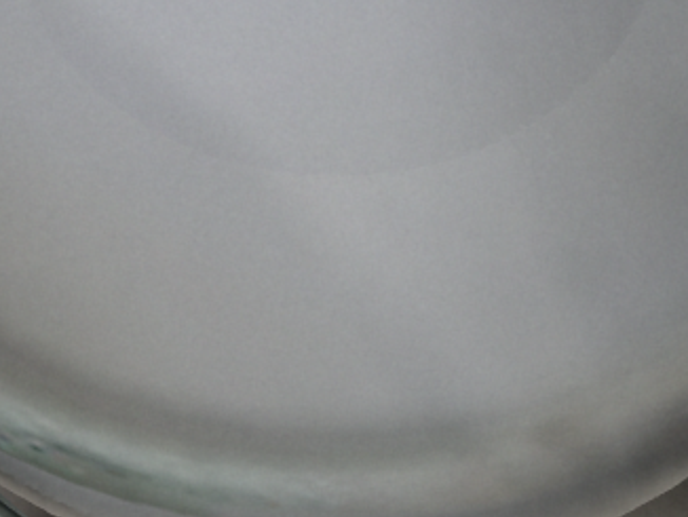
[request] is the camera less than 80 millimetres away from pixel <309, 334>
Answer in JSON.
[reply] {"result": false}
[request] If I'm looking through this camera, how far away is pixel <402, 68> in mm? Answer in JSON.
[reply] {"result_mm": 141}
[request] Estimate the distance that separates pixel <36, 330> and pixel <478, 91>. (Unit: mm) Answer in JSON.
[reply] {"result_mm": 58}
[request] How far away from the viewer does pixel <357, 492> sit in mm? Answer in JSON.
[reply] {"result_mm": 121}
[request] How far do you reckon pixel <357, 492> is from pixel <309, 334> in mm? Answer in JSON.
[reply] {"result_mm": 18}
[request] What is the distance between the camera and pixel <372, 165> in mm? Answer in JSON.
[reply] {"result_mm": 136}
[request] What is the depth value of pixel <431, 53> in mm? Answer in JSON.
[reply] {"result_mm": 142}
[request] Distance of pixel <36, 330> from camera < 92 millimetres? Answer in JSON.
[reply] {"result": false}
